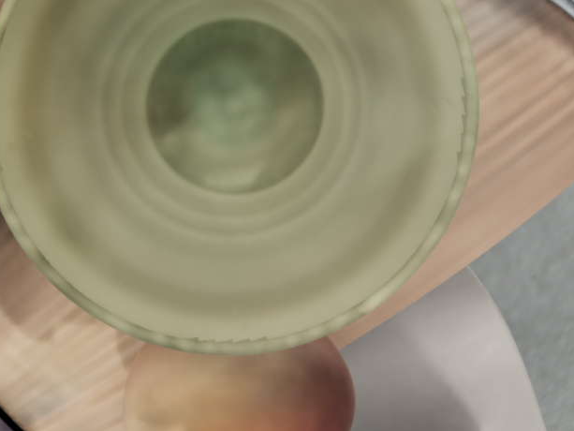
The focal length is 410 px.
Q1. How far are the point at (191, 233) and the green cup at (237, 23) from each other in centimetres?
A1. 7.0

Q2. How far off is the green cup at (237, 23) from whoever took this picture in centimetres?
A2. 12.2

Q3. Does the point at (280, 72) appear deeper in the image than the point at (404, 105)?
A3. Yes

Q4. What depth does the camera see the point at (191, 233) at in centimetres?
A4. 10.0

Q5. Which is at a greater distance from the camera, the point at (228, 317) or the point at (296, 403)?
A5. point at (296, 403)

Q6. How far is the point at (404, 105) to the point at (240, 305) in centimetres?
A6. 5.1

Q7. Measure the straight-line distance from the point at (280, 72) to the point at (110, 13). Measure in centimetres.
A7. 6.5

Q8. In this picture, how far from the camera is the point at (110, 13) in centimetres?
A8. 7.5

